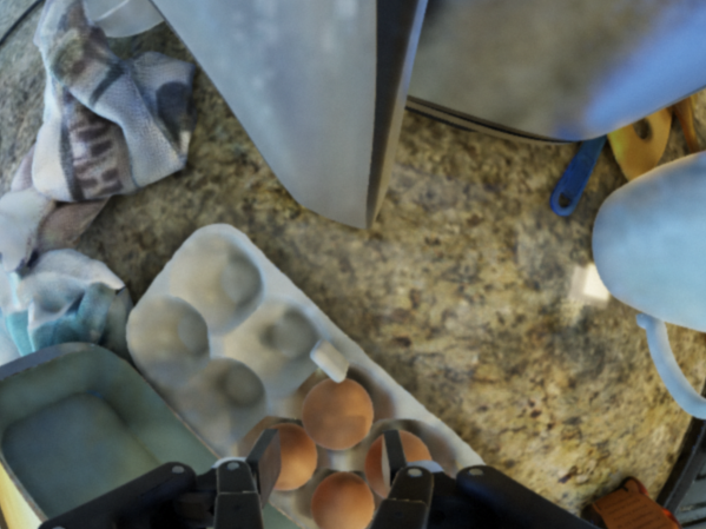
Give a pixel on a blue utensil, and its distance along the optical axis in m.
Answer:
[569, 179], 0.185 m

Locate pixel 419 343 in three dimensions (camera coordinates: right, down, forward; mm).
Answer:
(38, 45, 197)

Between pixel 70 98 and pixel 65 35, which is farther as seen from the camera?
pixel 70 98

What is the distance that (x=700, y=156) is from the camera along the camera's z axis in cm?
9.8

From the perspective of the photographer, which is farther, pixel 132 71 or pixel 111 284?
pixel 132 71

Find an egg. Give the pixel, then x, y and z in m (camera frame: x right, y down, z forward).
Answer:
(337, 409), at (-0.007, 0.066, 0.152)

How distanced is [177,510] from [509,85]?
17.8 centimetres

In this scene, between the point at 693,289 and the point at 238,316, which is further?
the point at 238,316

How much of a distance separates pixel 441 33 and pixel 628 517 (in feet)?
1.000

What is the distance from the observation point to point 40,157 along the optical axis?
152 millimetres

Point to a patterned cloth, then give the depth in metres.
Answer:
[106,147], 0.181 metres

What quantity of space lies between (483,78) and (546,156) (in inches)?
4.52

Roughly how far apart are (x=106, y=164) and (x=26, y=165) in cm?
11.6

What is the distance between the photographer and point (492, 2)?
6.6cm

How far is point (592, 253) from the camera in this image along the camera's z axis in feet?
0.618

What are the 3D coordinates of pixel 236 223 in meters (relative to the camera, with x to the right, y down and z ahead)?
(-0.070, -0.025, 0.204)

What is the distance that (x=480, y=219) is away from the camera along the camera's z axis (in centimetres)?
19.4

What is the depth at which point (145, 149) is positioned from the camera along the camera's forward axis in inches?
6.95

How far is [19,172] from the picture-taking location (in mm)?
192

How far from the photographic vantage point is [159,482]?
8.0 centimetres
